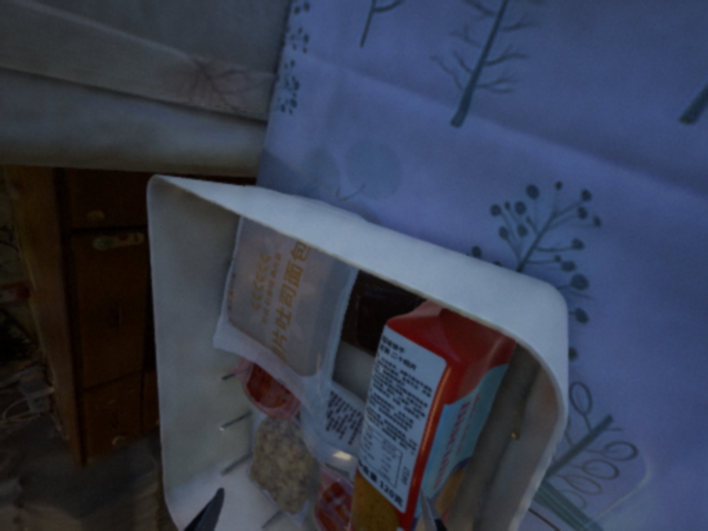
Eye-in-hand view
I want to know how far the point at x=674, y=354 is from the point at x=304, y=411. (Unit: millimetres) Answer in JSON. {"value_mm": 216}
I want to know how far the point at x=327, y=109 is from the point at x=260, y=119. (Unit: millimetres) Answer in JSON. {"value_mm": 73}
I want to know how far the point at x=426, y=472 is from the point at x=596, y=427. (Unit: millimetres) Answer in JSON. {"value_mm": 82}
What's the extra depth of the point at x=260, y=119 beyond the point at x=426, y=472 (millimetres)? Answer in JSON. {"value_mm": 126}
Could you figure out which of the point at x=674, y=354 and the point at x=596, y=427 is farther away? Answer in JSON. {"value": "point at x=596, y=427"}
